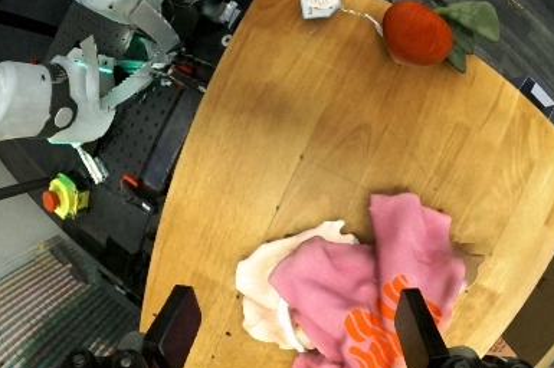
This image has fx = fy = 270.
gripper-frame in-plane fingertip move to the leafy red produce @ (422, 40): 111 mm to the right; 135 mm up
the pale cloth @ (249, 275) vs pixel (471, 135) closer to fingers: The pale cloth @ (249, 275)
Wrist camera up/down from the tool axis toward pixel (35, 135): Up
